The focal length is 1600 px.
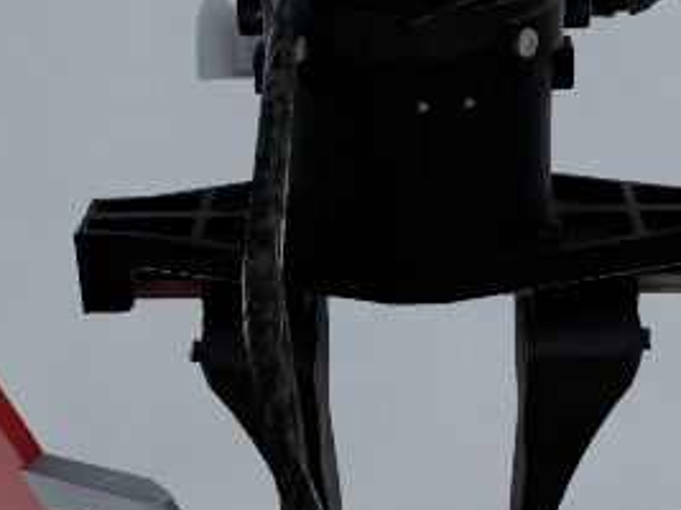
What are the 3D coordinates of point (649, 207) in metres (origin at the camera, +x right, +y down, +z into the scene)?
(0.066, -0.010, 0.339)

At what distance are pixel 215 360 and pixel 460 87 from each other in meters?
0.08

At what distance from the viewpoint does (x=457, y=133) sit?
1.005 ft

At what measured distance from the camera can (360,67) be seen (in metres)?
0.30

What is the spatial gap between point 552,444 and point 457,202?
6.6 centimetres

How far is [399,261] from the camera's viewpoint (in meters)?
0.32

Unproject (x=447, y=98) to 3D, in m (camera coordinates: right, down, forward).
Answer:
(0.020, -0.030, 0.303)

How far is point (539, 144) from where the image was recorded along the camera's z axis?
0.32 m

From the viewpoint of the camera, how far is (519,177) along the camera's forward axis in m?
0.32

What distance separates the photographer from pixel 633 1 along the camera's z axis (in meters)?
0.40

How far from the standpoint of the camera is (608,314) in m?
0.34

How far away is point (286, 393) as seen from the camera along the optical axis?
211 millimetres

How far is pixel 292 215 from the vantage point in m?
0.33

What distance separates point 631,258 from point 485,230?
0.03 metres

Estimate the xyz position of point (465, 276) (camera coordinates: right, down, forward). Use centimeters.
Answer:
(2.5, 0.4, 31.7)
